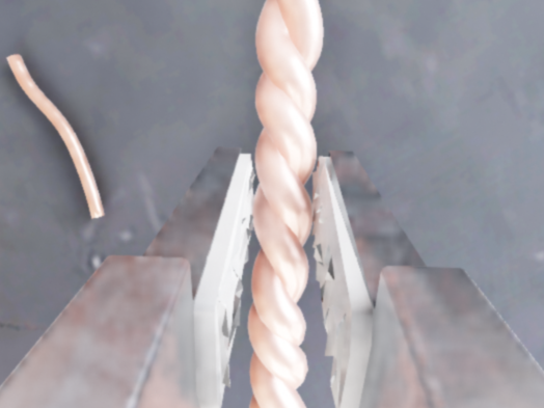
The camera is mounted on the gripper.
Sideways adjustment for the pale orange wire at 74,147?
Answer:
left 2.4 inches
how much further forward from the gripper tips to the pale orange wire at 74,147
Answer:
1.5 inches
